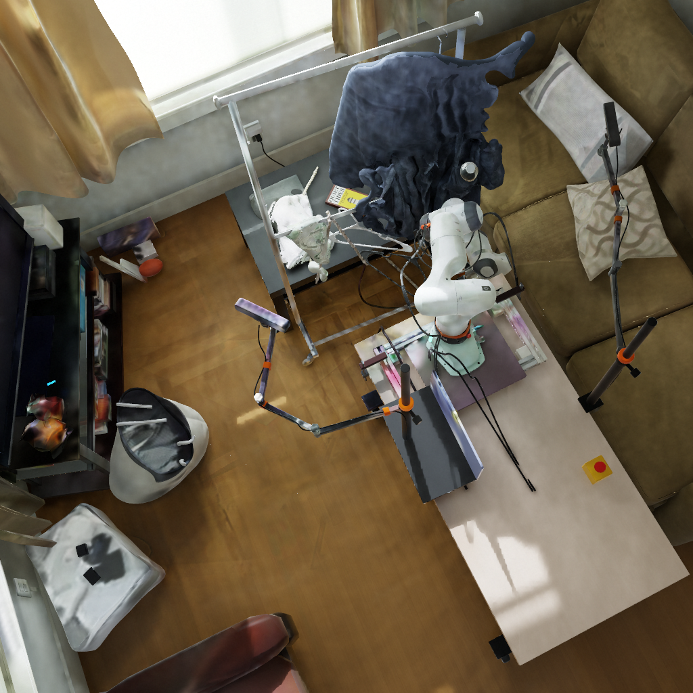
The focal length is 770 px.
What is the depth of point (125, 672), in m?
3.161
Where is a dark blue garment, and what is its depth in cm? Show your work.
Pixel: (409, 130)
Endpoints: (339, 106), (498, 142)
Size in the image = sqrt((498 - 339)**2 + (142 - 106)**2) = 163 px
Real size ~ 54.5 cm
Depth = focal length * real size / size in the image = 770 * 54.5 / 163 = 257.5 cm
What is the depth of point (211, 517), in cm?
336.4
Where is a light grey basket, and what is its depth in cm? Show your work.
Pixel: (149, 470)
Endpoints: (114, 443), (204, 453)
Size in the image = sqrt((204 - 114)**2 + (453 - 443)**2) = 91 px
Real size ~ 38.3 cm
Depth = focal length * real size / size in the image = 770 * 38.3 / 91 = 324.1 cm
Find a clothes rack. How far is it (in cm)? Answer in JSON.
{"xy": [448, 28], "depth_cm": 220.6}
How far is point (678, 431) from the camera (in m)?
2.899
